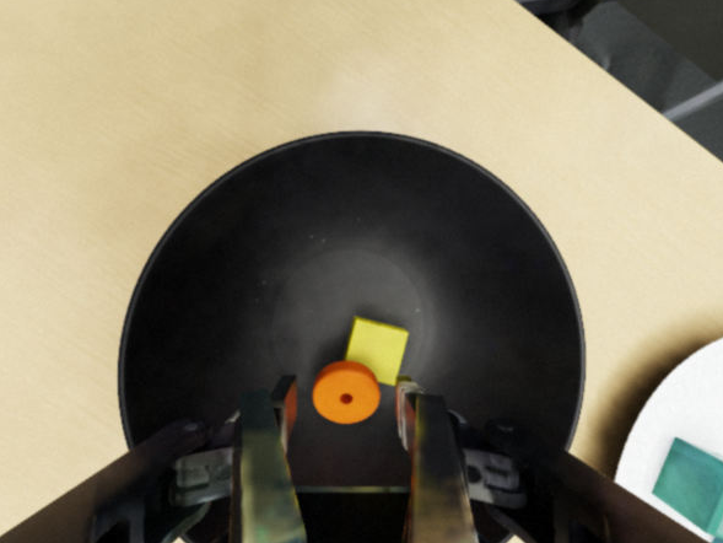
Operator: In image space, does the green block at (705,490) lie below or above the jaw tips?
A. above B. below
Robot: B
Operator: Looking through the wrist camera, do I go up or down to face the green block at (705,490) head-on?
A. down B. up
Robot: A
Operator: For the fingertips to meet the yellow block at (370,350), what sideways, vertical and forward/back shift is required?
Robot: 1.4 cm to the right, then 1.8 cm up, then 1.0 cm forward
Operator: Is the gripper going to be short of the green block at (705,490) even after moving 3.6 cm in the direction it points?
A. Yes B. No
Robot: B
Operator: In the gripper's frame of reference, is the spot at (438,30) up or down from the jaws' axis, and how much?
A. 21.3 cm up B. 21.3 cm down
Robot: A
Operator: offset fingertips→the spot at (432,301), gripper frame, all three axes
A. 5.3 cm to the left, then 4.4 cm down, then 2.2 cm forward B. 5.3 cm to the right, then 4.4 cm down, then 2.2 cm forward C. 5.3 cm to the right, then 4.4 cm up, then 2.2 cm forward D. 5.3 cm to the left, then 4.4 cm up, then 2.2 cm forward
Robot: C
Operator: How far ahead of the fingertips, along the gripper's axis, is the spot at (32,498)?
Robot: 1.0 cm
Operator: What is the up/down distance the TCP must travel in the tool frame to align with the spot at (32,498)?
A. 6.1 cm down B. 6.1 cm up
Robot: A
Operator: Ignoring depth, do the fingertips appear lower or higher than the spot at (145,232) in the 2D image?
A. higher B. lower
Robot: B
